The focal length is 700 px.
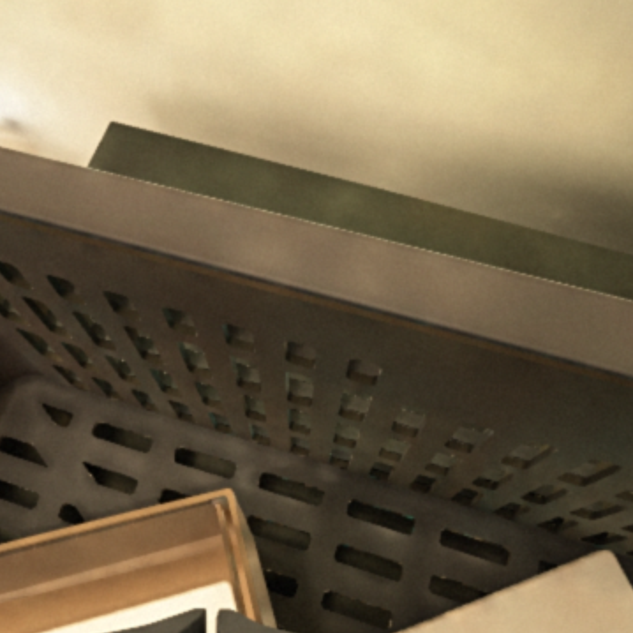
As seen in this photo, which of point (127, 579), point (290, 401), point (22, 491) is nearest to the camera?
point (290, 401)

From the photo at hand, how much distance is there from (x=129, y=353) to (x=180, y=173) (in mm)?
199

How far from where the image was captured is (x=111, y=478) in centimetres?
34.8

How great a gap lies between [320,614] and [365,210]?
0.728 ft

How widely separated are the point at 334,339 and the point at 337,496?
0.156 meters

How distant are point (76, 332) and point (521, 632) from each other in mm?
206

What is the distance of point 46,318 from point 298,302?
0.401ft

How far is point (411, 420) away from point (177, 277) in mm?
106

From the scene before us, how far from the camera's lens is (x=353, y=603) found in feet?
1.086

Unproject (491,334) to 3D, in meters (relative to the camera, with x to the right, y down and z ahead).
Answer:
(0.038, 0.004, 0.161)

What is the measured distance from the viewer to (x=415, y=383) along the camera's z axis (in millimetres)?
194

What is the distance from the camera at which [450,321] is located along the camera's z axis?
0.162m

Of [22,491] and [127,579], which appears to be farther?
[22,491]

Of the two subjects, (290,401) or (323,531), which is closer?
(290,401)

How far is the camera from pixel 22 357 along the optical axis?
310 mm

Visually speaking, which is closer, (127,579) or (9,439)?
(127,579)

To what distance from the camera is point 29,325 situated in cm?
25.2

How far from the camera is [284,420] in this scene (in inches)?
10.65

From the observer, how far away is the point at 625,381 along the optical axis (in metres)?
0.160

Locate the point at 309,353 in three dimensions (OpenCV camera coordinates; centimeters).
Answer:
(-0.3, 1.1, 21.1)

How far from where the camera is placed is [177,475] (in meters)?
0.319

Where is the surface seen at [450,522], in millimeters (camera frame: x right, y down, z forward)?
(58, 91, 315)

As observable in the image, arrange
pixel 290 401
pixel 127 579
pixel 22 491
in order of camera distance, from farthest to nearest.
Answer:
pixel 22 491, pixel 127 579, pixel 290 401
